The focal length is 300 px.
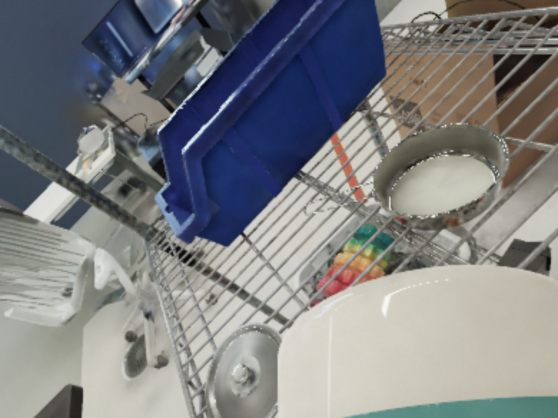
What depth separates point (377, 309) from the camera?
8.7 cm

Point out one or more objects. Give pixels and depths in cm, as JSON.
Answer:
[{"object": "small silver saucepan", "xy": [442, 173], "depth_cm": 27.9}, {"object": "blue plastic bin", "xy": [239, 102], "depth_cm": 30.3}]

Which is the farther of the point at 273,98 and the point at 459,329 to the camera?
the point at 273,98

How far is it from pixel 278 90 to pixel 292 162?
88 millimetres

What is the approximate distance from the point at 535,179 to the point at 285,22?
948 millimetres

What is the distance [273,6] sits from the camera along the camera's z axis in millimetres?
415

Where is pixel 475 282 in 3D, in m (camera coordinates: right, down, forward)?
(0.055, 0.022, 0.085)

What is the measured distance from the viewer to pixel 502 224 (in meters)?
0.92

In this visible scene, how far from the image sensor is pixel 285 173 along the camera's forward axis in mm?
387

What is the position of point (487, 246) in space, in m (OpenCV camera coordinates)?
(0.612, 0.121, 0.905)

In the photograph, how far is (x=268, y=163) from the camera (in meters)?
0.36

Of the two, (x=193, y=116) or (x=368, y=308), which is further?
(x=193, y=116)

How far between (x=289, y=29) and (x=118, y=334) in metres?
1.87

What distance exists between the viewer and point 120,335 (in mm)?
1639

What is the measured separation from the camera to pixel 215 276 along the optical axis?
649 millimetres

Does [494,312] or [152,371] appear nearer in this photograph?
[494,312]

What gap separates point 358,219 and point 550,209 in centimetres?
53.2

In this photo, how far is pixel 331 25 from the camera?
13.32 inches
